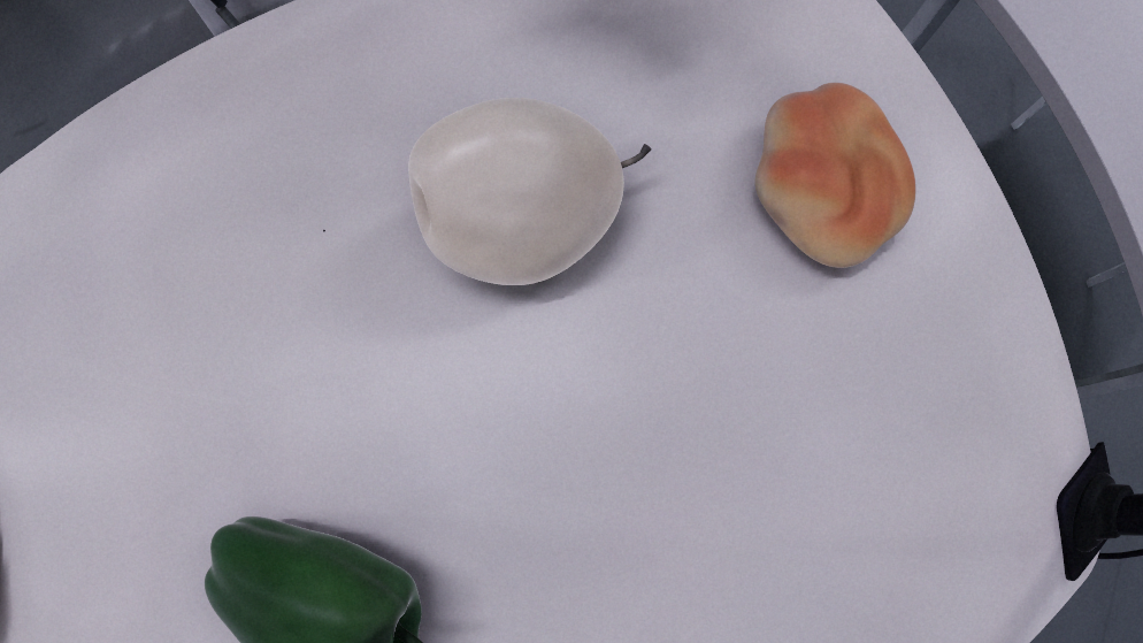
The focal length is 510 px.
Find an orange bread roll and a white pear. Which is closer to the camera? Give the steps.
Orange bread roll: pixel (830, 205), depth ~ 20.6 cm
White pear: pixel (524, 220), depth ~ 18.4 cm
Depths: 18.4 < 20.6
Closer: white pear
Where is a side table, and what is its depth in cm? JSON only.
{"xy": [1075, 62], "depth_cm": 29.3}
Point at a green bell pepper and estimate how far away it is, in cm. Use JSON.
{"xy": [291, 573], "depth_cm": 14.3}
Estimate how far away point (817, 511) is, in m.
0.196
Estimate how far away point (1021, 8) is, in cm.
31.3
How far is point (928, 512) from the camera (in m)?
0.189
